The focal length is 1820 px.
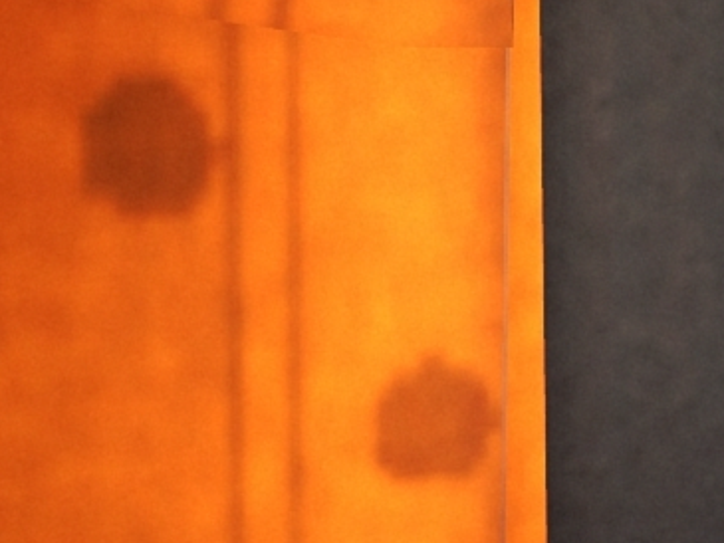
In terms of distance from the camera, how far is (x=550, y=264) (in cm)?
12.9

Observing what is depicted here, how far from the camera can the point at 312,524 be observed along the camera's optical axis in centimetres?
11.4

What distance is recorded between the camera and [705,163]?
130 mm

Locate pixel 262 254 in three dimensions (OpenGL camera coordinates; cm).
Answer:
(-0.6, 0.1, -11.0)

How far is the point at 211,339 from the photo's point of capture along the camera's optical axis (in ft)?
0.361

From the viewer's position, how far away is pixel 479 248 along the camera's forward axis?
0.115 metres

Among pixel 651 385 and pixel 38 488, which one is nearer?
pixel 38 488

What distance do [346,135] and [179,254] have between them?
0.041 ft

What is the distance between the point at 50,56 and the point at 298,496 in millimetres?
31

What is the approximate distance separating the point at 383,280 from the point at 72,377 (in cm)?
2.0

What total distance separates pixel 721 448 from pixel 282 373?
0.125 feet

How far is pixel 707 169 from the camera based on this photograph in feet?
0.427

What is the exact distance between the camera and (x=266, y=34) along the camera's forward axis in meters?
0.109

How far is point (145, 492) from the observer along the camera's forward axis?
4.33 inches

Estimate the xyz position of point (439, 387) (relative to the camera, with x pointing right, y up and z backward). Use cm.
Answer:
(0.5, -0.7, -11.5)

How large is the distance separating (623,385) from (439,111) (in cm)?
2.9

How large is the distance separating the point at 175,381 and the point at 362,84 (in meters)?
0.021

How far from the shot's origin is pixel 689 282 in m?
0.131

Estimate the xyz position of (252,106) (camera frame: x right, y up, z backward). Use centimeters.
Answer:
(-0.7, 1.0, -10.9)
